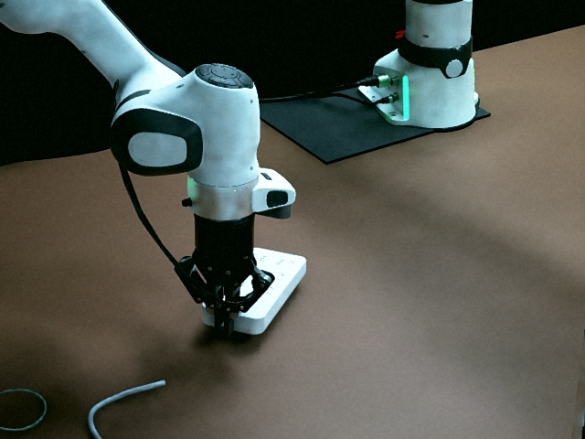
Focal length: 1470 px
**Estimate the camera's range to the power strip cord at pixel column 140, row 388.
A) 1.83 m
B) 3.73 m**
A)

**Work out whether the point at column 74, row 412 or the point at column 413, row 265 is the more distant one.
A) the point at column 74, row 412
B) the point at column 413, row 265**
B)

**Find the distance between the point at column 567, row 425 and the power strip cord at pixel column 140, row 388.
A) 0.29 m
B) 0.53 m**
B)

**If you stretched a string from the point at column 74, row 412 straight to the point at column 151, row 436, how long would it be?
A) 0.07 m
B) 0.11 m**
B)

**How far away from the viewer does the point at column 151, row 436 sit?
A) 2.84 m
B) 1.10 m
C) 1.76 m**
C)

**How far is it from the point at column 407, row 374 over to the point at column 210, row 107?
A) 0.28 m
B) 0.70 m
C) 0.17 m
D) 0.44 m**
D)

